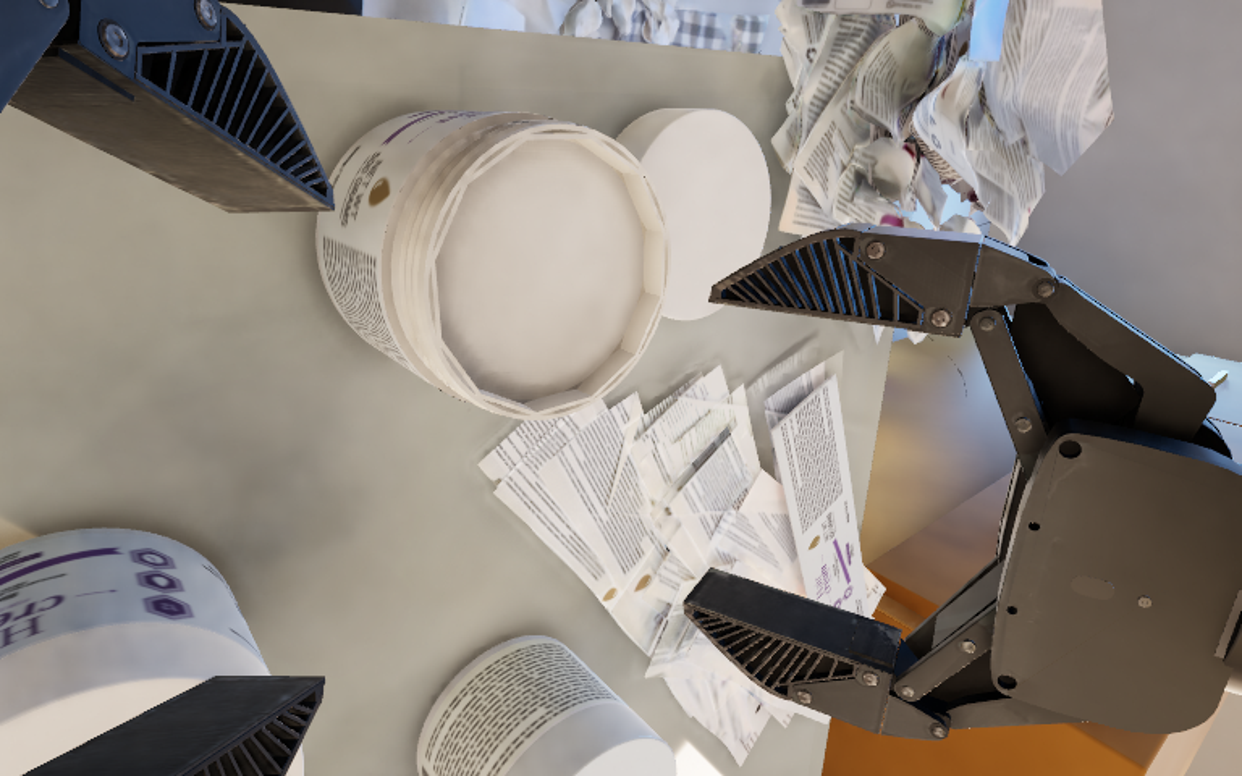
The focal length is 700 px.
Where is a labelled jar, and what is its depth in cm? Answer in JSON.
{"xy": [487, 705], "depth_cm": 34.1}
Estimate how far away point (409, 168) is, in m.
0.21
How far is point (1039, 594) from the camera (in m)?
0.18
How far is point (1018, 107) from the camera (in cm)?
41.7
